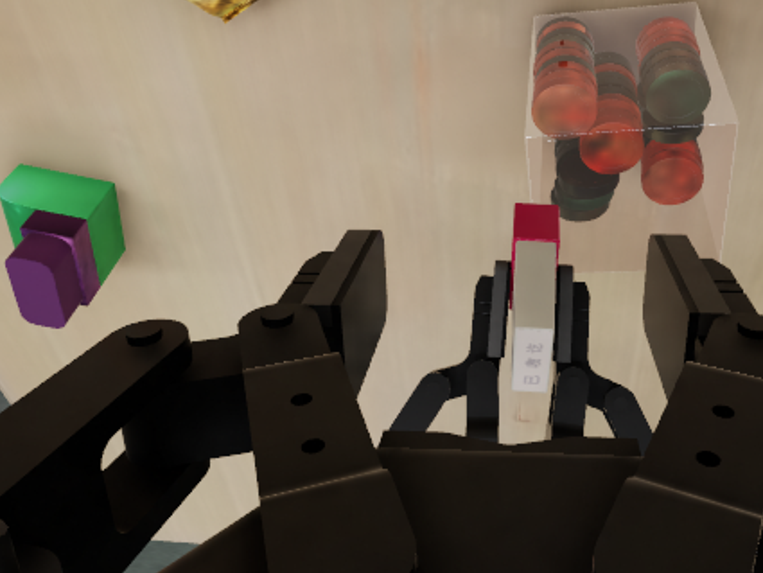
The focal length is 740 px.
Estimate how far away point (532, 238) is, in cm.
27.8
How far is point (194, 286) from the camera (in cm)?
54.9
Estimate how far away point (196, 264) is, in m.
0.534
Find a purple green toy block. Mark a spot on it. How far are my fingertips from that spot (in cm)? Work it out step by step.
Where the fingertips would meet: at (513, 279), depth ≈ 15.5 cm
Purple green toy block: at (60, 270), depth ≈ 44.4 cm
Ahead = object depth - fingertip depth = 44.4 - 15.5 = 28.9 cm
Right of the fingertips ≈ -25.5 cm
Down from the fingertips ≈ 1.4 cm
Straight-line distance = √(ahead² + right² + down²) = √(28.9² + (-25.5)² + 1.4²) = 38.6 cm
